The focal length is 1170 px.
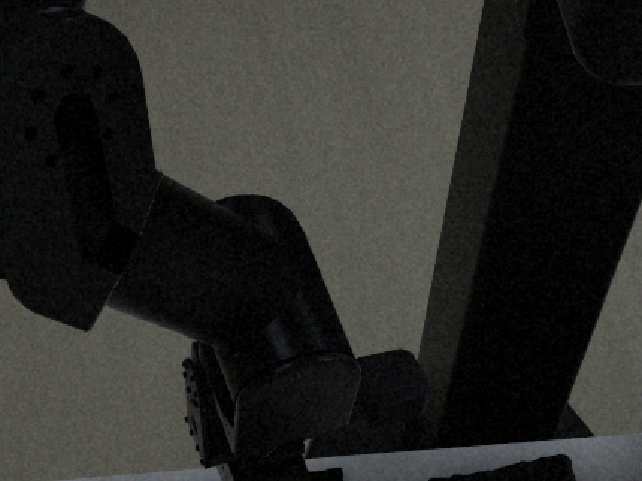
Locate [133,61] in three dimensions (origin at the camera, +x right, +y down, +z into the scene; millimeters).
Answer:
(-74, -70, 487)

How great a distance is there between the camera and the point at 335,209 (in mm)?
2328

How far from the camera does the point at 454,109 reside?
8.383 feet

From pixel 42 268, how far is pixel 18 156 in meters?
0.052

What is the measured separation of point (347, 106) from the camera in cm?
254.2

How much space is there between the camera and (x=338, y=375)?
0.673 metres

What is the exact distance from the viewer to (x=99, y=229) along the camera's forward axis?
0.512m

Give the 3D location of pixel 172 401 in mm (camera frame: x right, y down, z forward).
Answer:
(-251, 273, 1994)

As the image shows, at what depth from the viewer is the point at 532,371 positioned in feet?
4.214

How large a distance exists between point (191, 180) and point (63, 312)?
73.61 inches

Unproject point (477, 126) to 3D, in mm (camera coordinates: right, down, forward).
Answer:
(151, -109, 1144)

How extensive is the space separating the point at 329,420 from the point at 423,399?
14.4 centimetres

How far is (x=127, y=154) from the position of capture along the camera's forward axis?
0.499 meters

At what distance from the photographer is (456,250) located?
4.107 ft

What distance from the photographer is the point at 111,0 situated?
9.007 ft
